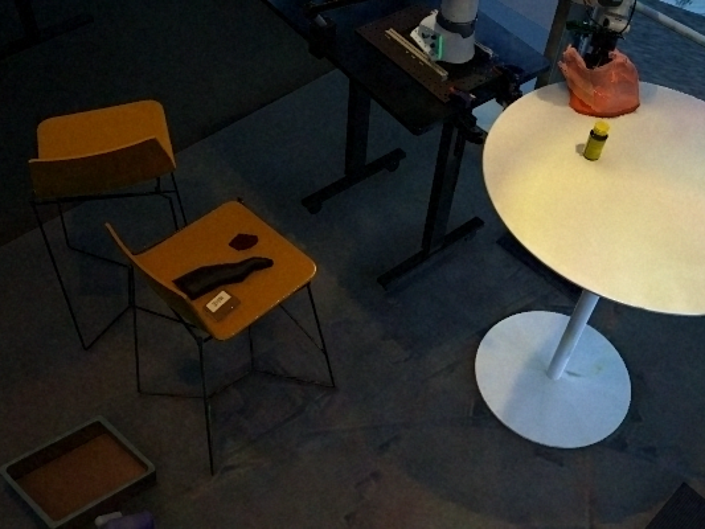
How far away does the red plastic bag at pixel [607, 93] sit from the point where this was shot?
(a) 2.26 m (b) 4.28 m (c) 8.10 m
a
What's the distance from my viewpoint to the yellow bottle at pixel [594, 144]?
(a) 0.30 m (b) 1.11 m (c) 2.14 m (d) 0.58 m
c
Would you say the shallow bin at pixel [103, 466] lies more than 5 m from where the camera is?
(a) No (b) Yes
a
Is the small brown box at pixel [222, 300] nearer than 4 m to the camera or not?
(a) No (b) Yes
b
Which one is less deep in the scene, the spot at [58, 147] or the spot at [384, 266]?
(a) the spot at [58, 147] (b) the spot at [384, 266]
a
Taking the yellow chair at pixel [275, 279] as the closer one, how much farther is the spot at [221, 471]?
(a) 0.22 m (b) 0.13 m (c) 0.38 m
c
